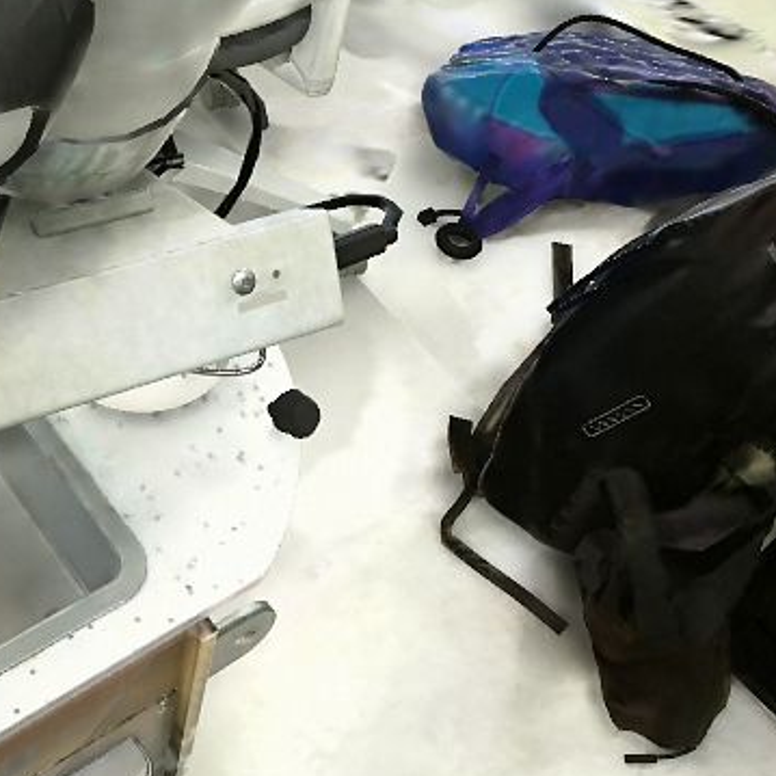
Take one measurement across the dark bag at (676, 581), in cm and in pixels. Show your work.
Physical span ≈ 17.6 cm
Edge pixels: (577, 544), (738, 605)
Span in pixels = √((738 − 577)² + (605 − 544)²) = 172 px
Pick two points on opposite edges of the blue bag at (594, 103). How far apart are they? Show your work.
Physical span ≈ 29.0 cm
Edge pixels: (571, 17), (622, 207)
Span in pixels = √((622 − 571)² + (207 − 17)²) = 197 px
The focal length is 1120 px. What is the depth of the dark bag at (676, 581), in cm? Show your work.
Depth = focal length × physical span / span in pixels = 1120 × 17.6 / 172 = 114.6 cm
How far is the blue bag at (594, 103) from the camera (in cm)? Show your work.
Depth = focal length × physical span / span in pixels = 1120 × 29.0 / 197 = 164.9 cm
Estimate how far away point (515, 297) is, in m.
1.587
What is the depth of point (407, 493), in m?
1.371
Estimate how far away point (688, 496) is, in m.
1.123
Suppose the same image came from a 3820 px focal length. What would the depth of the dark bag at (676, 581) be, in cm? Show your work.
Depth = focal length × physical span / span in pixels = 3820 × 17.6 / 172 = 390.9 cm
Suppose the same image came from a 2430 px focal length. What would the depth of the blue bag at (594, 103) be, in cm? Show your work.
Depth = focal length × physical span / span in pixels = 2430 × 29.0 / 197 = 357.7 cm
